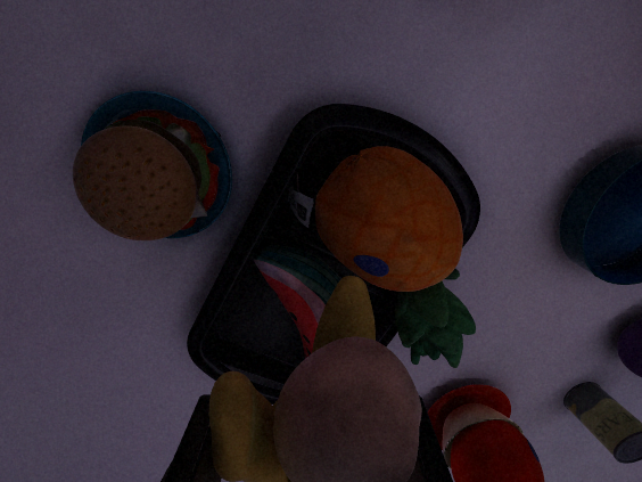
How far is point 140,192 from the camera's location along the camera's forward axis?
0.170 meters

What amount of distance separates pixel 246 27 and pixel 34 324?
0.956 ft

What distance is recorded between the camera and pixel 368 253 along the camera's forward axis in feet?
0.581

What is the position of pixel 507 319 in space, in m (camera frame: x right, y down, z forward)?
(0.181, 0.077, 0.311)

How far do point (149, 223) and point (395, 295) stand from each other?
194 mm

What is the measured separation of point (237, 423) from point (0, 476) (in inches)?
17.88

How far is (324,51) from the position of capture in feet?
0.700

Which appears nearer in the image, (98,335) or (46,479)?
(98,335)

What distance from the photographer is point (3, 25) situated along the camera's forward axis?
0.630 feet

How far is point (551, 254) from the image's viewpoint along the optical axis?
11.34 inches

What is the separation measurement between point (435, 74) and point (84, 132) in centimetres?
23.9

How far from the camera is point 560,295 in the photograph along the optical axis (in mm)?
306

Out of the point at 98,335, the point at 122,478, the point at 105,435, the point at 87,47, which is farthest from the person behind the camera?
the point at 122,478

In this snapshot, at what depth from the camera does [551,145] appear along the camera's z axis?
0.251 metres

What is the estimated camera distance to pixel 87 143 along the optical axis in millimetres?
167

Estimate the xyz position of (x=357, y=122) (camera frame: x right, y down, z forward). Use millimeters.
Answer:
(23, -74, 202)
